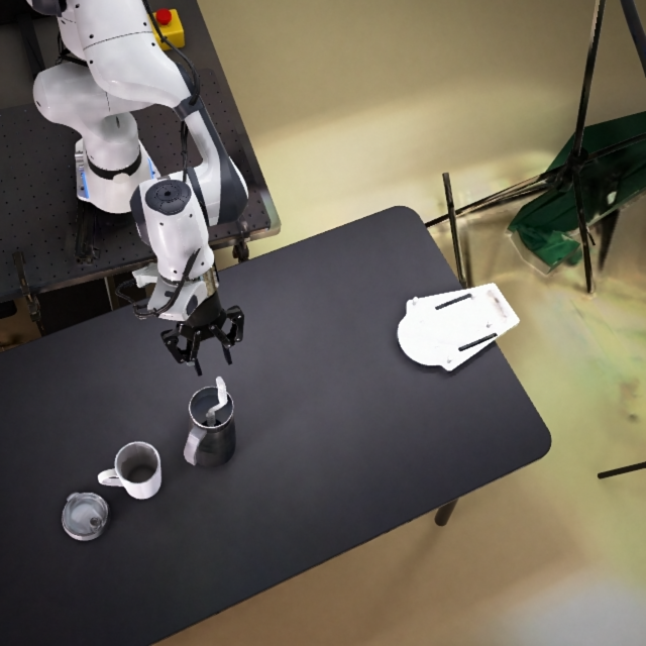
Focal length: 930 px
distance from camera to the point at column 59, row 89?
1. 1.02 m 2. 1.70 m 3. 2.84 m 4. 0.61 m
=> 2. 1.70 m
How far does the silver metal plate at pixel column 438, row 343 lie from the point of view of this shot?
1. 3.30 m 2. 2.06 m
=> 2. 2.06 m
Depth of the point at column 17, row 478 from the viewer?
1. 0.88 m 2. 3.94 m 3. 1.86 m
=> 3. 1.86 m
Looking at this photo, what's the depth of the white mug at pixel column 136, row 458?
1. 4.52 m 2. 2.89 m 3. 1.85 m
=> 3. 1.85 m
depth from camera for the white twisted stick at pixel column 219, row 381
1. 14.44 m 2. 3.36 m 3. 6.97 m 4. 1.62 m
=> 4. 1.62 m
